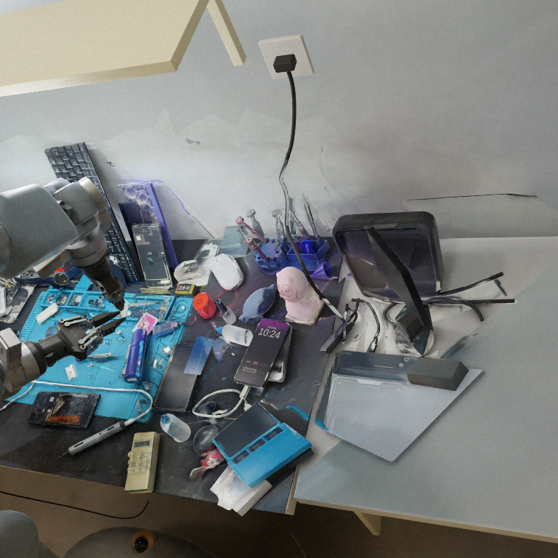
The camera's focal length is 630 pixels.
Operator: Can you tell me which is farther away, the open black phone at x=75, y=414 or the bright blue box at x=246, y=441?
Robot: the open black phone
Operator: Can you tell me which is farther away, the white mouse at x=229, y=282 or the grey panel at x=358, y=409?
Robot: the white mouse
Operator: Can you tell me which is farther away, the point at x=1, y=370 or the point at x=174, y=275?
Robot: the point at x=174, y=275
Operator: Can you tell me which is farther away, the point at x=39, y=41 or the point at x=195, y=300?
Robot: the point at x=195, y=300
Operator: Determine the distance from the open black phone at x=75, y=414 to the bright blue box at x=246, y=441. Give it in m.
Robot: approximately 0.43 m
